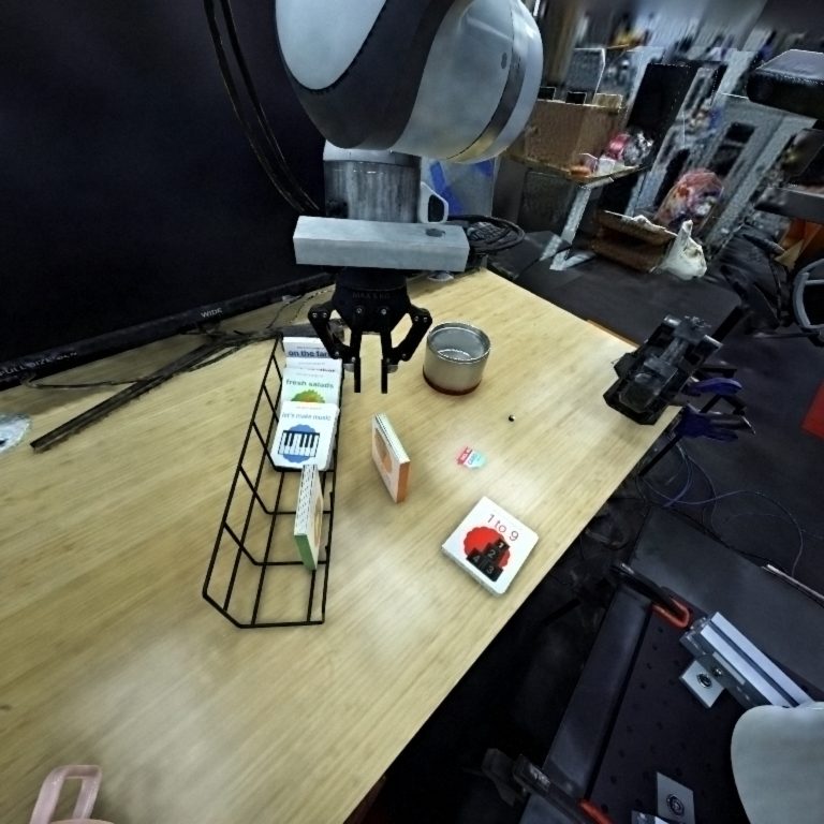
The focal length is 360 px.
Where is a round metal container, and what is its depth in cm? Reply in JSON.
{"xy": [456, 346], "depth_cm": 71.2}
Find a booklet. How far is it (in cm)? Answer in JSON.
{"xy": [312, 528], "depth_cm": 40.0}
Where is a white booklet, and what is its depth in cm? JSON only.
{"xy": [497, 538], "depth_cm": 47.3}
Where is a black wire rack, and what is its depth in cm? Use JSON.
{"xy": [224, 614], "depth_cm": 35.1}
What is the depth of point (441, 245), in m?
0.273
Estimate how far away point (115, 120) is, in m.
0.474
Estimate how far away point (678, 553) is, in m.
0.544
